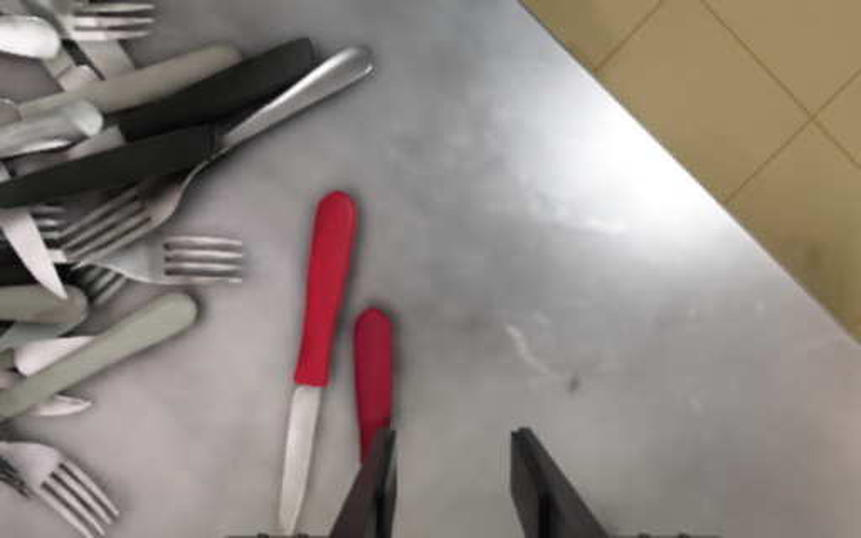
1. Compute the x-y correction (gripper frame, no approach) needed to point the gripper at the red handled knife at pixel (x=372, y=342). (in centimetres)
left: 3.7 centimetres; up: 3.0 centimetres
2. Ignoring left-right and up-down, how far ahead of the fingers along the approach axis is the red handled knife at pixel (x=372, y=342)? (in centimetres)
6.3 centimetres
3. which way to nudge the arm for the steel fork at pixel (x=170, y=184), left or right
left
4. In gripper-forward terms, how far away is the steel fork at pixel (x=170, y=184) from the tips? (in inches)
2.4 inches
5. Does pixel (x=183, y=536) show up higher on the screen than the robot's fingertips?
no
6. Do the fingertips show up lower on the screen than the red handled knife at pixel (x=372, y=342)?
yes
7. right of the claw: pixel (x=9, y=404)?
no
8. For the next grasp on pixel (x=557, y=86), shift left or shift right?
right
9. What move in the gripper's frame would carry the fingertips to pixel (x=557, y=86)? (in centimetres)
right: 5.4 centimetres; up: 15.6 centimetres; forward: 6.5 centimetres
